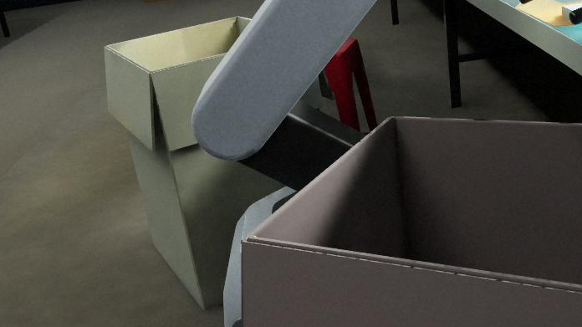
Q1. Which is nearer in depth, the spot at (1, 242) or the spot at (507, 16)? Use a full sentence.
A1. Between the spot at (1, 242) and the spot at (507, 16), the lens is nearest to the spot at (507, 16).

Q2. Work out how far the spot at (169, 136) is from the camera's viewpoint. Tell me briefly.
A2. The spot at (169, 136) sits 1.53 m from the camera.

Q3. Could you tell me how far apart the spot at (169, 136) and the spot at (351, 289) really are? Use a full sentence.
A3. The spot at (169, 136) and the spot at (351, 289) sit about 0.95 m from each other.

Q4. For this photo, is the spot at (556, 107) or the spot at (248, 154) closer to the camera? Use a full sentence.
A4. In this photo, of the spot at (556, 107) and the spot at (248, 154), the one closer to the camera is the spot at (248, 154).

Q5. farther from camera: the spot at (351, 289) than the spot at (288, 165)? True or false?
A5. false

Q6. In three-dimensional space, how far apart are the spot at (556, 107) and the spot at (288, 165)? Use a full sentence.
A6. The straight-line distance between the spot at (556, 107) and the spot at (288, 165) is 1.70 m.

